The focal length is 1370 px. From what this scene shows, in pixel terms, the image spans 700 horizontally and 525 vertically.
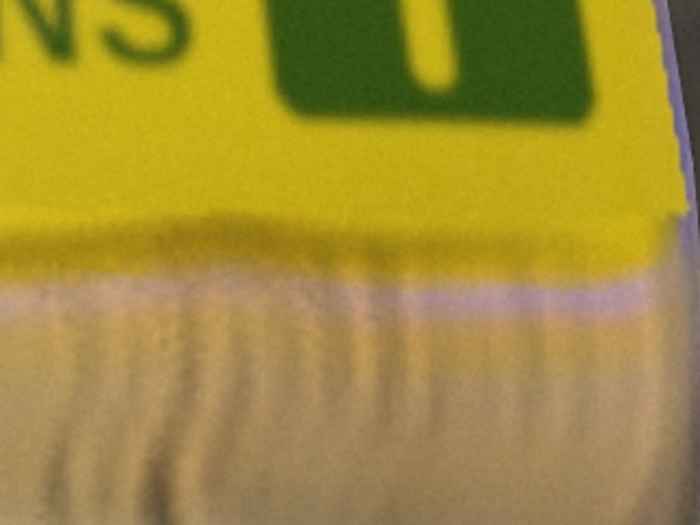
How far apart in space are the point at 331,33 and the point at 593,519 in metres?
0.041

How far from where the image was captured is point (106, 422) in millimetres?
98

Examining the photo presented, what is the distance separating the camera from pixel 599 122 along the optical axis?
0.112m

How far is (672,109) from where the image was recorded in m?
0.117

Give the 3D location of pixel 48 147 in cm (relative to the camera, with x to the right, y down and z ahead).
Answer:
(-2.3, -0.9, 10.2)

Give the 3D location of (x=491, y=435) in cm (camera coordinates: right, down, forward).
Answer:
(1.0, 1.2, 10.4)

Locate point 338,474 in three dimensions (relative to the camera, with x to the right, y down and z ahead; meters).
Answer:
(-0.001, 0.015, 0.101)

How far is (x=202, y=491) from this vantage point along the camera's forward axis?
3.87 inches

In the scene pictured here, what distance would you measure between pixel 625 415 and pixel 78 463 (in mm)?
40

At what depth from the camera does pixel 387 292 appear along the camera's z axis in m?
0.105

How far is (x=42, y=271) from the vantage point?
0.099 meters

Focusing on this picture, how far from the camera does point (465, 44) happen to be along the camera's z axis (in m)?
0.111

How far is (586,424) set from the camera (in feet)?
0.348

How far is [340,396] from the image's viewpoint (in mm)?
102

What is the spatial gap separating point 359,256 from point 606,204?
0.020 m
